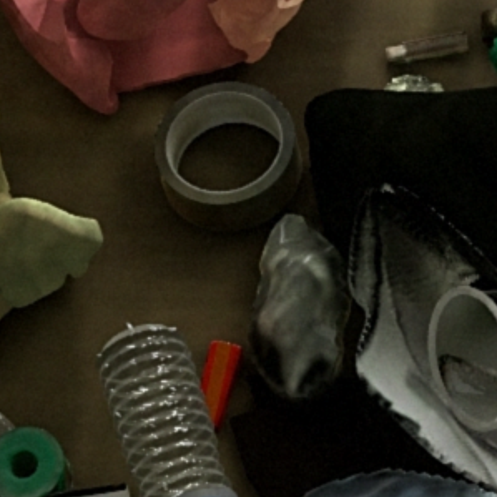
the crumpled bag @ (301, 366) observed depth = 1.8 m
